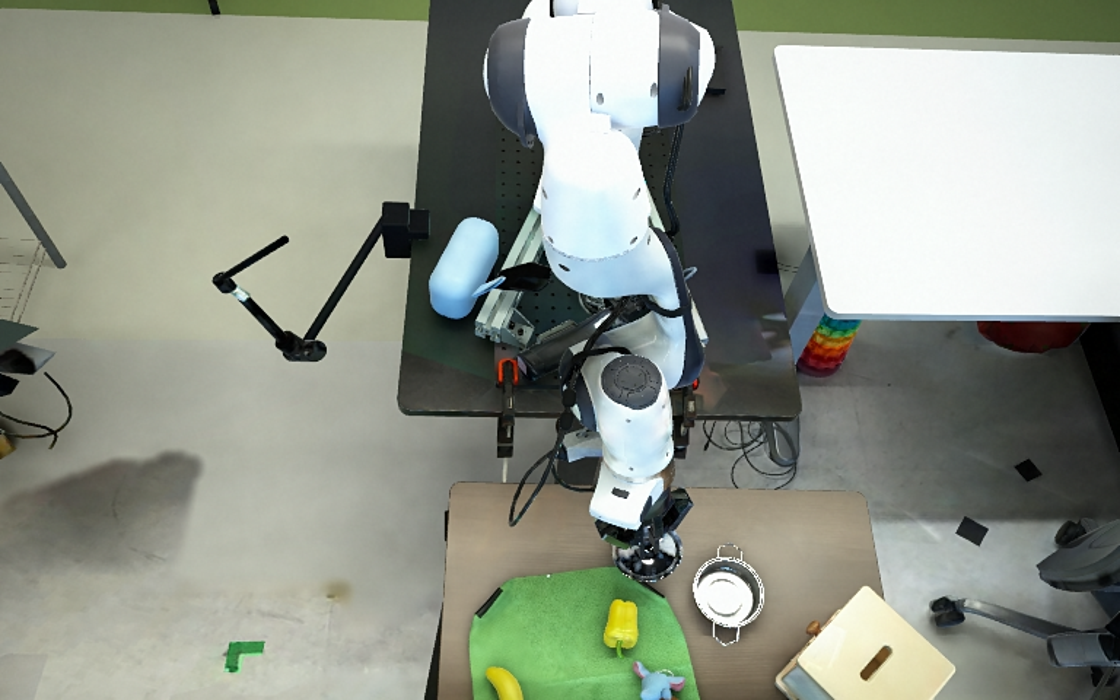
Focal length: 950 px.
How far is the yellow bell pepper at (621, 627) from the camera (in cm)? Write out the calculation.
Real size ≈ 7.1 cm
Edge pixels: (616, 653), (628, 600)
Size in pixels = √((628 - 616)² + (653 - 600)²) = 54 px
Depth = focal length · real size / size in pixels = 950 · 7.1 / 54 = 124.9 cm
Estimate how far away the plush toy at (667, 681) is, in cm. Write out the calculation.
Real size ≈ 5.7 cm
Edge pixels: (641, 681), (685, 681)
Size in pixels = 685 - 641 = 44 px
Depth = focal length · real size / size in pixels = 950 · 5.7 / 44 = 123.1 cm
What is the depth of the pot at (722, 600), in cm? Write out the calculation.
Real size ≈ 10.0 cm
Edge pixels: (709, 560), (746, 625)
Size in pixels = √((746 - 709)² + (625 - 560)²) = 75 px
Depth = focal length · real size / size in pixels = 950 · 10.0 / 75 = 126.7 cm
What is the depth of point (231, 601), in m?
1.991
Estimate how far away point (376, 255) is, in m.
2.466
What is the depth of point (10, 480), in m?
2.094
